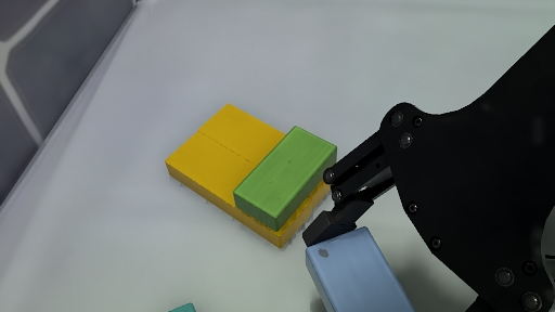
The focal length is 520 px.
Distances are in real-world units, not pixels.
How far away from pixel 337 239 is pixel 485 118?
0.287ft

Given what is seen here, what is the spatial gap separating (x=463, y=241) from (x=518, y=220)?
0.064 feet

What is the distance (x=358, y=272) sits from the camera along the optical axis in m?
0.222

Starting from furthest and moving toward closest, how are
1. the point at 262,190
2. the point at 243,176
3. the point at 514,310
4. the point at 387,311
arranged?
the point at 243,176 → the point at 262,190 → the point at 387,311 → the point at 514,310

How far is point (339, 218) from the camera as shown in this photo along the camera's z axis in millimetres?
224

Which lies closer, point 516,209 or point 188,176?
point 516,209

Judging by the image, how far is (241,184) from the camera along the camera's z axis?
287 mm

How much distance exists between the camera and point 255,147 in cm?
32.2

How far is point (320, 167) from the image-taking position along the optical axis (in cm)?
29.2

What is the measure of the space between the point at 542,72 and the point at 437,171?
46mm

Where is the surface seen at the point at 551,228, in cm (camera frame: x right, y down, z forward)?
(8.3, 2.2, 15.8)

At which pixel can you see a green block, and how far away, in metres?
(260, 200), 0.280 metres

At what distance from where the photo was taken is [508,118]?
16.8 centimetres

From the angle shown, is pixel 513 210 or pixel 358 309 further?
pixel 358 309

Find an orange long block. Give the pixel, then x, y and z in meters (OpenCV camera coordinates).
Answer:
[202, 171], at (-0.045, 0.009, 0.313)

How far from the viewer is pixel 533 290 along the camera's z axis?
0.505 ft

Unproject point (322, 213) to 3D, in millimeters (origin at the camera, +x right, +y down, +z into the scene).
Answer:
(20, 25, 227)

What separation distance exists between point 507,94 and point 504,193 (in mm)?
32

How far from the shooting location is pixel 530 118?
0.163 m
